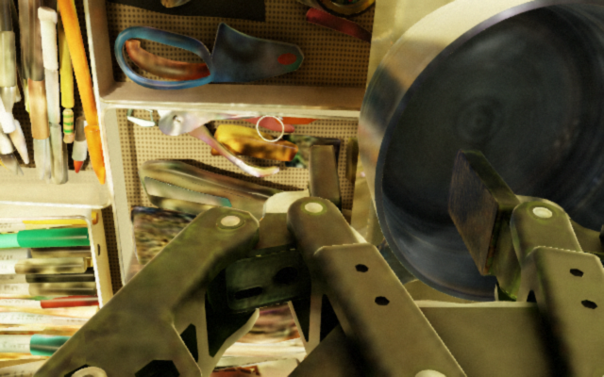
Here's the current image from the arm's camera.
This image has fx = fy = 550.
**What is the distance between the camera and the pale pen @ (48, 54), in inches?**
roughly 13.3in

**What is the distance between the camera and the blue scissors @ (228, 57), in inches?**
roughly 14.5in

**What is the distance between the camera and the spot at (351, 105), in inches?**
roughly 14.9in

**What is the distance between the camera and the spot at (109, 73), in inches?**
roughly 14.9in

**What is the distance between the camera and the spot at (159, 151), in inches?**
roughly 16.5in

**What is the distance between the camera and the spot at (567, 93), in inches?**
roughly 8.5in

